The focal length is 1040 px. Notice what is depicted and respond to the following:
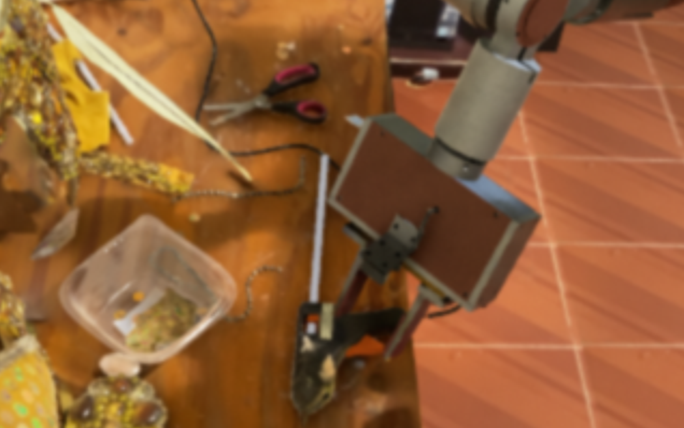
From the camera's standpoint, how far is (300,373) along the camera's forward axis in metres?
0.932

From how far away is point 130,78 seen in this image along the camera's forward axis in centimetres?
72.5

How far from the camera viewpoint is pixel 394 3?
7.540ft

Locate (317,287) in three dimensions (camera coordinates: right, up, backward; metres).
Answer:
(-0.023, -0.068, -1.005)

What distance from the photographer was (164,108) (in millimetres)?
728

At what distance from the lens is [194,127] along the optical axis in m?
0.735

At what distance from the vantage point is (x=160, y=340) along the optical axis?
0.960m

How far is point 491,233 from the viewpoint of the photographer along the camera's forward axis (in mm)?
772

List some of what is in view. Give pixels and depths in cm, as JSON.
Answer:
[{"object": "black glue gun", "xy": [315, 349], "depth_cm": 94.9}]

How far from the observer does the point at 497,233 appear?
76.9cm
